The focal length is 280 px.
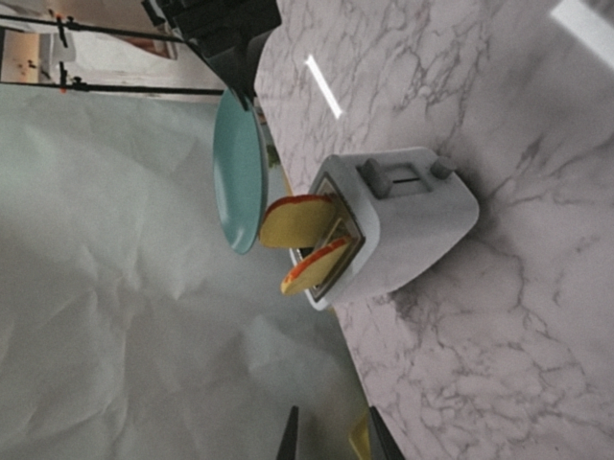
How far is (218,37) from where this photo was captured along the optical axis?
163mm

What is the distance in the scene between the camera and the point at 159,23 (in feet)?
0.692

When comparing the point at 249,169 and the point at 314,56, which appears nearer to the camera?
the point at 249,169

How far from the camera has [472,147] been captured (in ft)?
1.129

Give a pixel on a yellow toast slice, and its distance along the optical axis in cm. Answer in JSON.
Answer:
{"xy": [319, 262], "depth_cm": 30.7}

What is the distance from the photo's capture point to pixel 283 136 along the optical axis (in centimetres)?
81.5

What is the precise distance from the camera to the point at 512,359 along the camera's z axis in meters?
0.339

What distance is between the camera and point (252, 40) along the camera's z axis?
0.611 ft

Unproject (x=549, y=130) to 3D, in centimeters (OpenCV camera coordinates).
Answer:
(24.0, -9.8, 27.7)

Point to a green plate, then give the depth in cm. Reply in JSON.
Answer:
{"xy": [240, 183], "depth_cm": 34.5}

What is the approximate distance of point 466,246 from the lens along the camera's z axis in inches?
14.55

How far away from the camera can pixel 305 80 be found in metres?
0.663

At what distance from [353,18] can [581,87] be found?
1.250ft

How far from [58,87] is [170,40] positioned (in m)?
0.546

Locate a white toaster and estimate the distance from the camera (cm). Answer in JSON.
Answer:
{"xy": [397, 234], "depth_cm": 28.0}

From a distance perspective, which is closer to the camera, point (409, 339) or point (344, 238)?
point (344, 238)

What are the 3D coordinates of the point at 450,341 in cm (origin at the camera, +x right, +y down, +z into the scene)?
(21.3, 16.6, 41.3)

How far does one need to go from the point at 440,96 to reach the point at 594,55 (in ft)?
0.489

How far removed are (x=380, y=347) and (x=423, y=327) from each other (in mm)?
138

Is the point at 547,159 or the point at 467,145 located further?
the point at 467,145
